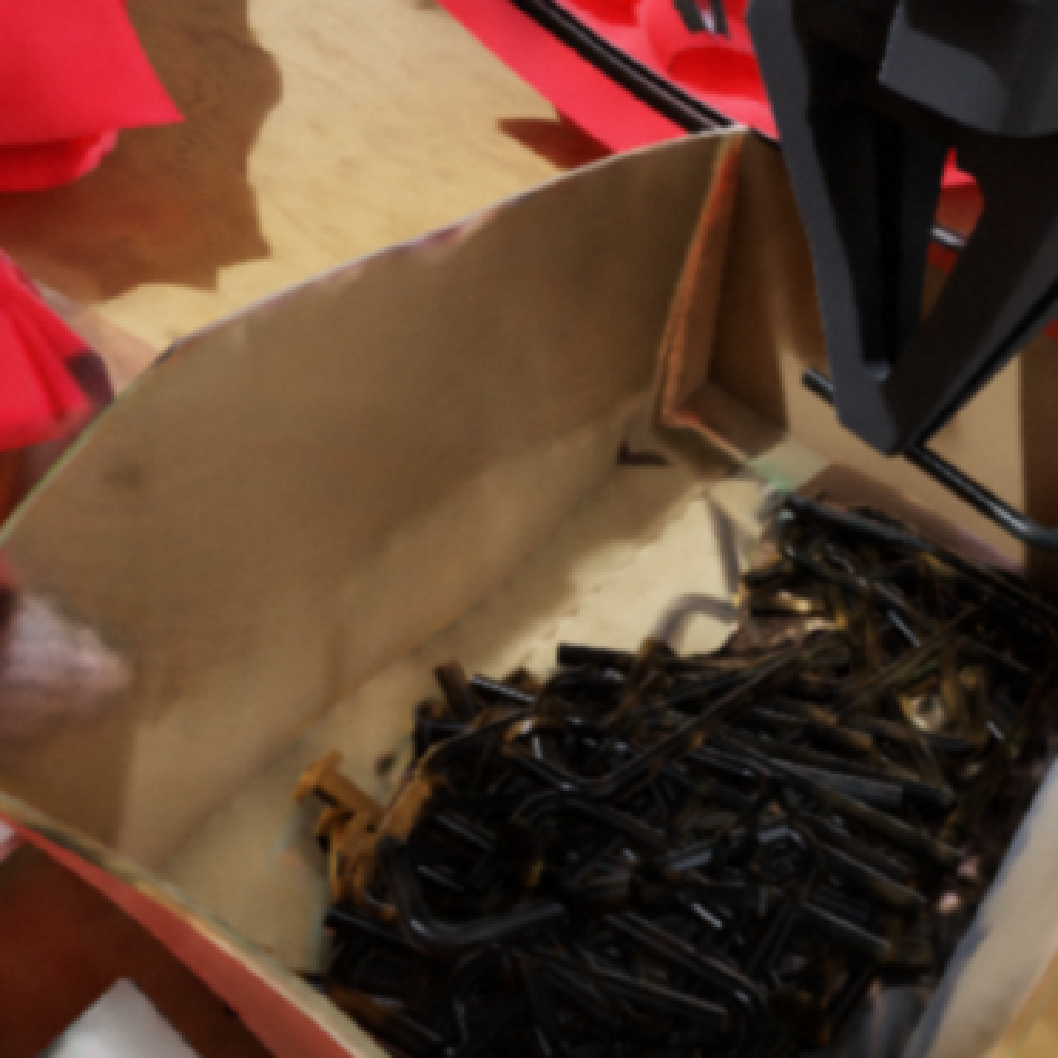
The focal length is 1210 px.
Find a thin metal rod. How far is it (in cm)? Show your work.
Pixel: (905, 538)
Edge pixels: (782, 499), (932, 552)
Size in pixels = √((932 − 782)² + (552 − 499)²) = 159 px
True size ≈ 3.6 cm
Distance from the camera = focal length × true size ÷ size in pixels = 1210 × 3.6 ÷ 159 = 27.4 cm
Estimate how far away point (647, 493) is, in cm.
27.7
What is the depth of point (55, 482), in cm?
16.4
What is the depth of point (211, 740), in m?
0.199
